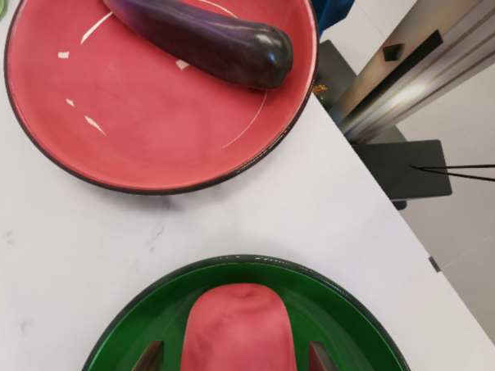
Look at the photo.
**How much left-right adjustment before the fingers are lined up with the purple eggplant at (176, 33)? Tell me briefly.**
Around 4.9 cm left.

**How much left-right adjustment before the fingers are lined up with point (306, 20)? Tell me briefly.**
Around 5.5 cm right.

**How much left-right adjustment before the fingers are lined up with point (326, 315)? Tell me briefly.**
Around 6.9 cm right.

**How much left-right adjustment before the fingers are lined up with point (141, 349)? Tell me briefly.**
Around 7.3 cm left.

